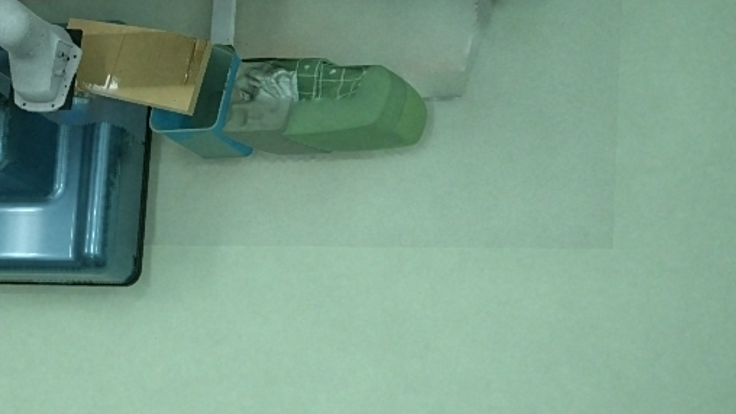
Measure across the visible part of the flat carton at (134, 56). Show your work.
True size ≈ 20.3 cm
Endpoints: (126, 101), (141, 27)
Apparent size = sqrt((141 - 126)^2 + (101 - 27)^2) = 76 px
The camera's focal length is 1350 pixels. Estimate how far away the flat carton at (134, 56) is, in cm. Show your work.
Distance = focal length * true size / apparent size = 1350 * 20.3 / 76 = 360.6 cm
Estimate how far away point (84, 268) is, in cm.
368.1
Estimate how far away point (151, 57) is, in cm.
361.6
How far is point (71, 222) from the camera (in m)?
3.697
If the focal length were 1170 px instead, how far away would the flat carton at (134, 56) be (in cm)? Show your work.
Distance = focal length * true size / apparent size = 1170 * 20.3 / 76 = 312.5 cm
